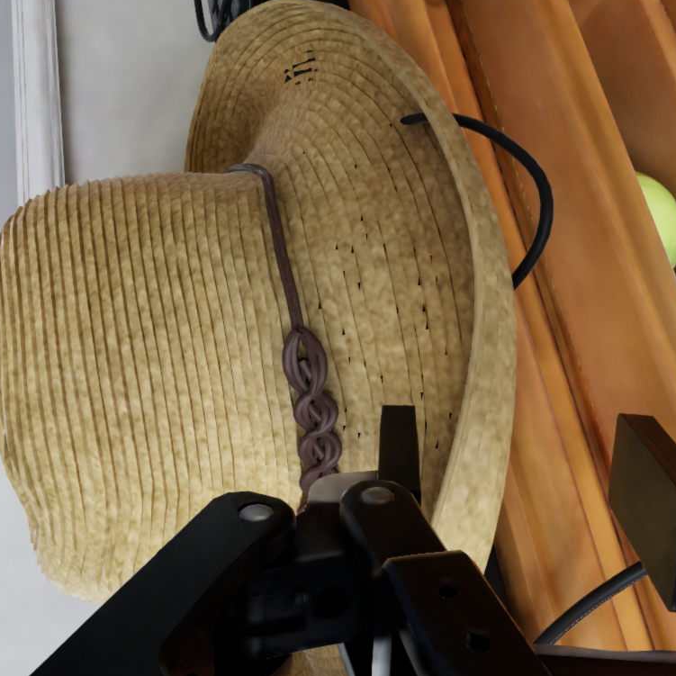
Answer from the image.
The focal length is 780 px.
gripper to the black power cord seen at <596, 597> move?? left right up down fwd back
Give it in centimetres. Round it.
Right by 3 centimetres, then down by 5 centimetres, then forward by 1 centimetre
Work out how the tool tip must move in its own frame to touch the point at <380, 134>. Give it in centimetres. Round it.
Left by 3 centimetres, then up by 6 centimetres, then forward by 11 centimetres
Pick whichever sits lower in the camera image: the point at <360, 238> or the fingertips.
The fingertips
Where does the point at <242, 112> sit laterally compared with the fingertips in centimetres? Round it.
Left by 10 centimetres
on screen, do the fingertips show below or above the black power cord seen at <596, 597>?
Above
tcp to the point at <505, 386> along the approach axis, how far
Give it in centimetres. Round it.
3 centimetres
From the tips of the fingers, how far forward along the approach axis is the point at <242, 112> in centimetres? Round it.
23 centimetres
